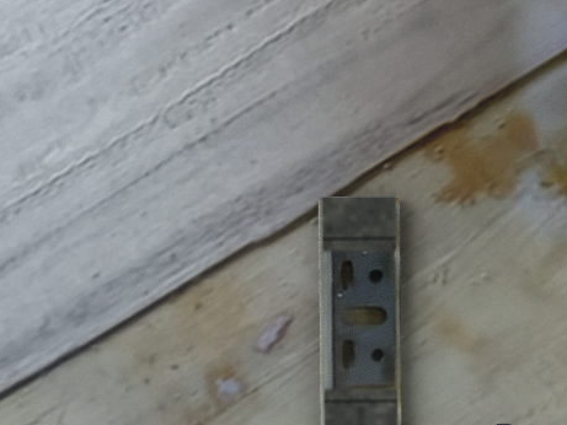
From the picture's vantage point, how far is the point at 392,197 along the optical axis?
0.461 feet

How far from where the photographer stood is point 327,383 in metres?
0.141

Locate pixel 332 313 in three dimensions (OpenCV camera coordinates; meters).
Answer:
(0.018, 0.034, 0.142)

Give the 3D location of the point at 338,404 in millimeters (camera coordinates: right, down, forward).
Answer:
(19, 64, 140)

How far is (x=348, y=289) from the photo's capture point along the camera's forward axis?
142 millimetres

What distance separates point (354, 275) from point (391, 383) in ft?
0.124

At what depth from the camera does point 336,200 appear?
0.144 m

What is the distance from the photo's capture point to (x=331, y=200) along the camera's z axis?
144mm

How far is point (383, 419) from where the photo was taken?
0.138 metres

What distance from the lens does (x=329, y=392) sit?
141 millimetres

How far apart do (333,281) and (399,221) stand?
0.029 m

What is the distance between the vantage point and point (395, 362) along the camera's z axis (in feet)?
0.452

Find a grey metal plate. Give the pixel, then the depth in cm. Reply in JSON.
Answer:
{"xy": [351, 280], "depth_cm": 14.2}
